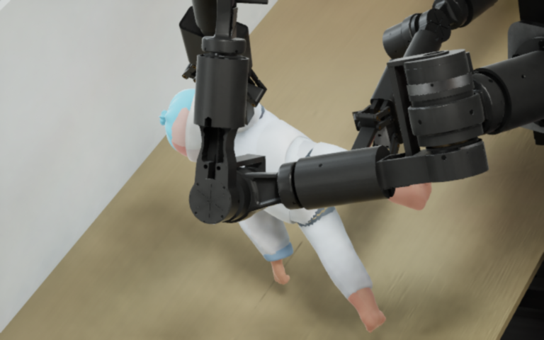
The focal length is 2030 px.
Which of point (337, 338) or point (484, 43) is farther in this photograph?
point (484, 43)

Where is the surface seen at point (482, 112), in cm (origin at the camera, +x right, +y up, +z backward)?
(28.0, 7.6, -270.4)

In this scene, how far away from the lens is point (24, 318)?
340.7 centimetres

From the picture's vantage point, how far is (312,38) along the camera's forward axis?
4.014 metres

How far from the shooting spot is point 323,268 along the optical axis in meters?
3.381

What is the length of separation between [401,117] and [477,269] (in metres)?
0.647

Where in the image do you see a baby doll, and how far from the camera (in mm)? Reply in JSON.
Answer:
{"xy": [334, 256], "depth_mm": 3136}

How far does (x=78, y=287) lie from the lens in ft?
11.328

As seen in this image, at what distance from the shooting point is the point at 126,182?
12.135ft

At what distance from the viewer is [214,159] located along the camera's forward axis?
280.9 cm

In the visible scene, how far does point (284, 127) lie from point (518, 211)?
1.692ft

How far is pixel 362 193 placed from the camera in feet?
9.037

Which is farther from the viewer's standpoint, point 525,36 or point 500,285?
point 500,285

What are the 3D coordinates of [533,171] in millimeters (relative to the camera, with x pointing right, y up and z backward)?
(451, -2, -3509)

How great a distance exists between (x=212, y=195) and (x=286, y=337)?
0.517 meters

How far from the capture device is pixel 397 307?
3259 mm

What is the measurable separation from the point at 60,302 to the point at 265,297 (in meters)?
0.357

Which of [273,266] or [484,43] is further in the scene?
[484,43]
